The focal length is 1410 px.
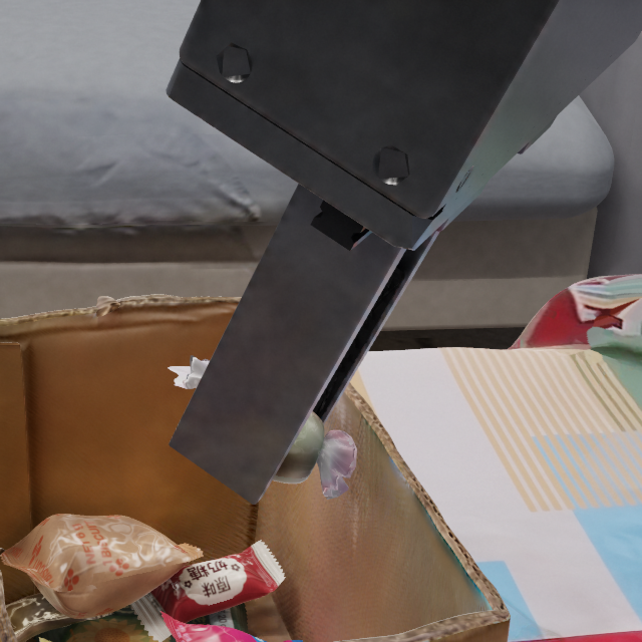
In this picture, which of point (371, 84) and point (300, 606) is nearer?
point (371, 84)

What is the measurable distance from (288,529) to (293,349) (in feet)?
1.16

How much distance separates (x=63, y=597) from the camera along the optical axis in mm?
564

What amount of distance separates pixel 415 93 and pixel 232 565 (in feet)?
1.47

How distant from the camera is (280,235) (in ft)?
0.91

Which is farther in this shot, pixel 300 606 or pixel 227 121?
pixel 300 606

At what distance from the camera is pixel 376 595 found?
53.3cm

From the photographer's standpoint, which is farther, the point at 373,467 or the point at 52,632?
the point at 52,632

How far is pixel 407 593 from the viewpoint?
504 mm

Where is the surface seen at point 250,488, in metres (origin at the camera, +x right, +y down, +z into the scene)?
(-0.015, 0.036, 0.306)

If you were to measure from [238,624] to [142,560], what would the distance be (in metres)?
0.06

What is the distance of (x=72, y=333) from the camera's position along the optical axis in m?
0.59

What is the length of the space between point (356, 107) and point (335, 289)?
0.09 metres

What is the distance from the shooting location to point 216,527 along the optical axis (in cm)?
66.2

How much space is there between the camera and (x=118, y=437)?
624 millimetres

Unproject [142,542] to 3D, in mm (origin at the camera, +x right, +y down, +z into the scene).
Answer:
(-75, 93, 595)

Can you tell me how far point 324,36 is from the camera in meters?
0.19
